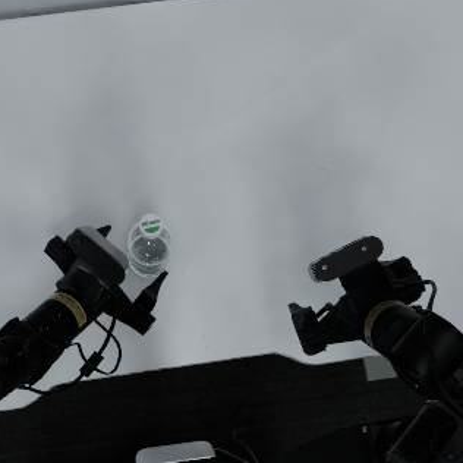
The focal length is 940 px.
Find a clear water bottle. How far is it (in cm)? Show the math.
Position in the image: (157, 257)
Opposite edges: (129, 248), (171, 250)
Span in pixels = sqrt((171 - 129)**2 + (250 - 248)**2) = 42 px
Actual span ~ 5.7 cm
Depth = focal length * actual span / span in pixels = 940 * 5.7 / 42 = 127.6 cm
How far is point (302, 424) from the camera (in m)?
2.022
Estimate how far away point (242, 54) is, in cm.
147.3
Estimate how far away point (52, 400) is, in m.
2.026
